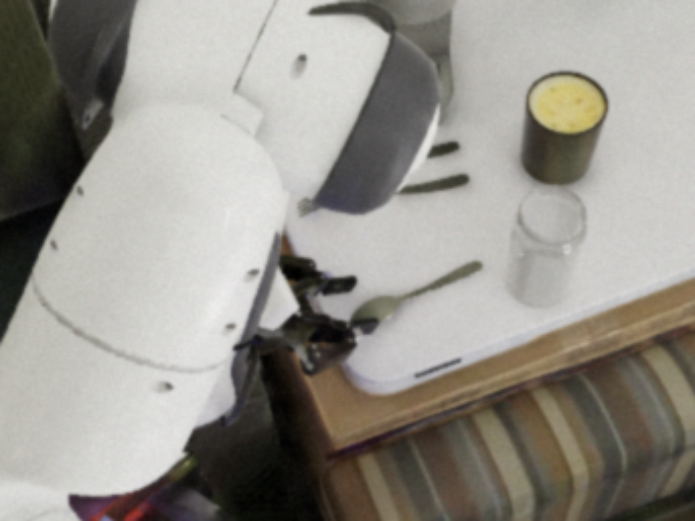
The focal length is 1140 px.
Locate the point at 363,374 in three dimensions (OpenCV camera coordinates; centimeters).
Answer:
(1.7, 12.0, 120.5)

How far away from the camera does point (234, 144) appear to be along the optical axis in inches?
21.36

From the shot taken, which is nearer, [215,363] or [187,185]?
[187,185]

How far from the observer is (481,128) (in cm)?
136.8

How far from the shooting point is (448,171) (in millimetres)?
1337

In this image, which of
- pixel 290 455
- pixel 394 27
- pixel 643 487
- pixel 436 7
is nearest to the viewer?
pixel 394 27

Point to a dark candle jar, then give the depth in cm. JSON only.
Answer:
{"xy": [564, 124], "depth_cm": 124.7}

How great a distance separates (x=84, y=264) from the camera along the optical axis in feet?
1.75

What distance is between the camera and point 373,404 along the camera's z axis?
1229 millimetres

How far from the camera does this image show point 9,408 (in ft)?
1.85

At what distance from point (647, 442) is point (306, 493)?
76.3 cm

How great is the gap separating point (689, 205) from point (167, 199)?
911mm

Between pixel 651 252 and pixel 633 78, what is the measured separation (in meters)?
0.25

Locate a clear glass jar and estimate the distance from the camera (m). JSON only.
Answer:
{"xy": [537, 266], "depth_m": 1.161}

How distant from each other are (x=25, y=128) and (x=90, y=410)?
1.03 meters

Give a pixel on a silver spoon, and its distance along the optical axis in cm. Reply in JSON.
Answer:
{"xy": [377, 305], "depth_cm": 123.3}

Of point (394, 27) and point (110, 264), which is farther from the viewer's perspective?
point (394, 27)

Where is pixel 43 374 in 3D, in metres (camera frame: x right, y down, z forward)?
(-0.148, 0.055, 0.550)

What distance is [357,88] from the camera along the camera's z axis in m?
0.59

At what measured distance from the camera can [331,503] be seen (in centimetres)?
120.3
